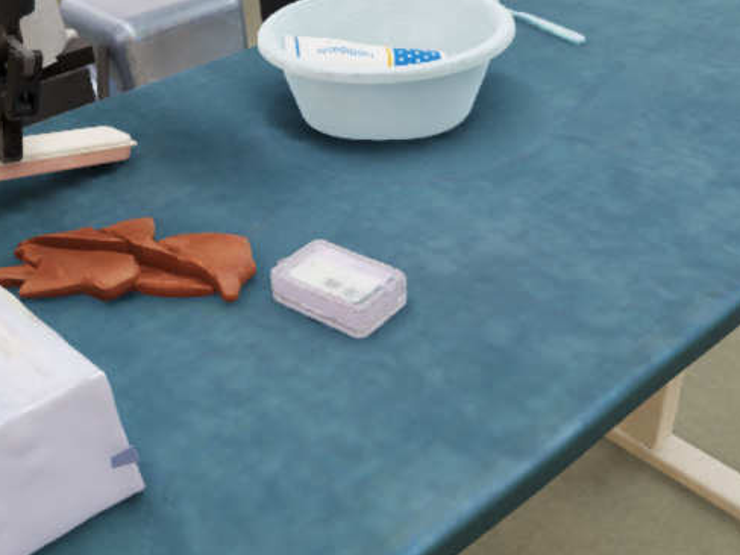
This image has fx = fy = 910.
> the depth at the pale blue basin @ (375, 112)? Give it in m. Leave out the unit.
0.865
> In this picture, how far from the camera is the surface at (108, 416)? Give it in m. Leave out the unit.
0.503
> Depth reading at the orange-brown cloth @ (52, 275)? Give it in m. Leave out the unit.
0.707
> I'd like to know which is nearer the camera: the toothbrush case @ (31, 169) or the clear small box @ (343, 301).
clear small box
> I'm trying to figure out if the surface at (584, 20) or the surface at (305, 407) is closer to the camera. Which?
surface at (305, 407)
